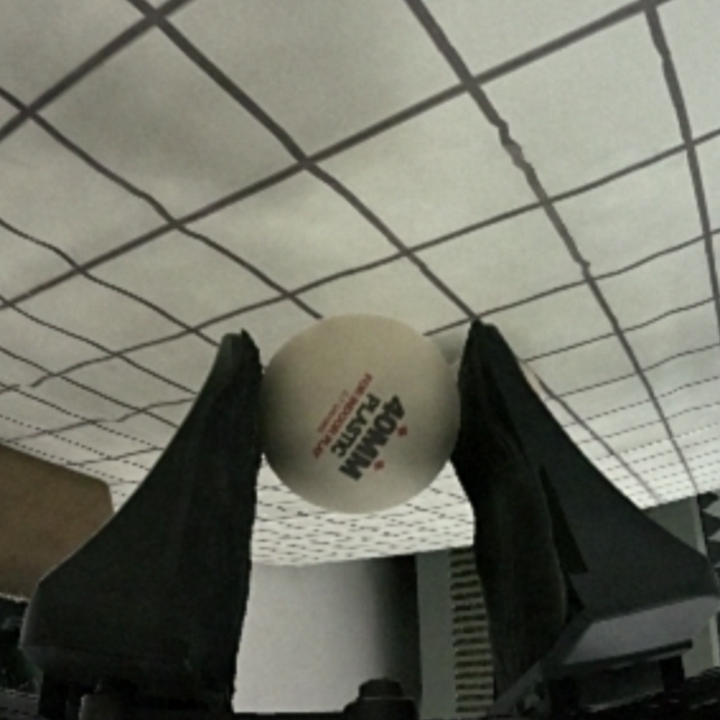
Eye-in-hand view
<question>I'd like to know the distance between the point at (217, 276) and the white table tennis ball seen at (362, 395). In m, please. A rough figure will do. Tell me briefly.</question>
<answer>I get 0.09 m.</answer>
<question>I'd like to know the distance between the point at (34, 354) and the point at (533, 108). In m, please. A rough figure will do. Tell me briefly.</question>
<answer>I get 0.20 m.</answer>
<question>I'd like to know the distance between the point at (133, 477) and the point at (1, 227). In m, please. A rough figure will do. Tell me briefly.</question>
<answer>I get 0.27 m.</answer>
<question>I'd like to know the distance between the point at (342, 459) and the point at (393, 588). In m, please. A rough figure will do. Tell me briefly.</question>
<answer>I get 1.10 m.</answer>
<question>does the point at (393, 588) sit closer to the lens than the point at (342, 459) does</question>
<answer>no</answer>
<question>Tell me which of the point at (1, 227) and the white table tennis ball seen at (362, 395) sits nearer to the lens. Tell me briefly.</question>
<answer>Going with the white table tennis ball seen at (362, 395).</answer>
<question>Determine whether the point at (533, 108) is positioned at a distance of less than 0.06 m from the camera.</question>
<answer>no</answer>
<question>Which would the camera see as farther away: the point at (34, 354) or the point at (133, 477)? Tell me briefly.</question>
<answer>I'd go with the point at (133, 477).</answer>
